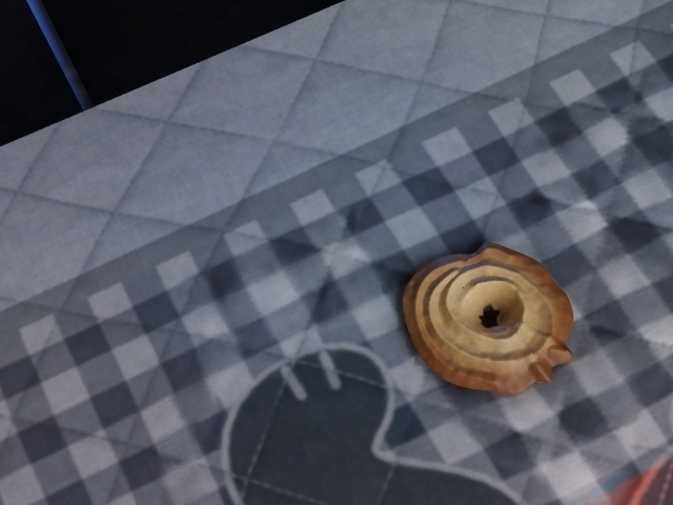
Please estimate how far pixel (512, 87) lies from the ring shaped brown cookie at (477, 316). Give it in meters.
0.076

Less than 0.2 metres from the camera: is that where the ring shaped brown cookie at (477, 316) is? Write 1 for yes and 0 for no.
0

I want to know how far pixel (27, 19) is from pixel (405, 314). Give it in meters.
0.256

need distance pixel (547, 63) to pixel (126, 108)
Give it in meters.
0.128

